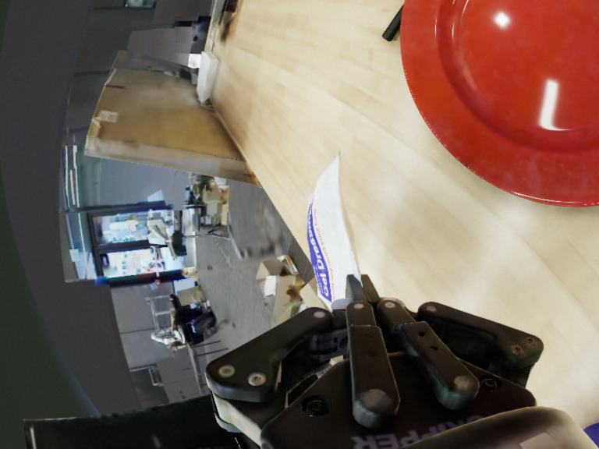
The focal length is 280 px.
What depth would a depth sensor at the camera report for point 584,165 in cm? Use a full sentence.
Relative to the camera, point 584,165 sits at a depth of 10.7 centimetres.

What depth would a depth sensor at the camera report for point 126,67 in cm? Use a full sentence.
Relative to the camera, point 126,67 sits at a depth of 90.0 centimetres.

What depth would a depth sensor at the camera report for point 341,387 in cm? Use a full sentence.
Relative to the camera, point 341,387 sits at a depth of 7.2 centimetres.

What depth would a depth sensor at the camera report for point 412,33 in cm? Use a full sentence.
Relative to the camera, point 412,33 sits at a depth of 19.9 centimetres.

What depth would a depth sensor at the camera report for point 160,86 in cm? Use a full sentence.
Relative to the camera, point 160,86 sits at a depth of 86.2 centimetres.

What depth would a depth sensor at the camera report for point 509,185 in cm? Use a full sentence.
Relative to the camera, point 509,185 sits at a depth of 15.3 centimetres.

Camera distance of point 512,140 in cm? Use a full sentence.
Measured from the camera, point 512,140 is 15.4 centimetres away.

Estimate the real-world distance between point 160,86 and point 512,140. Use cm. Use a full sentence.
The actual distance between point 160,86 and point 512,140 is close to 107.5 centimetres.

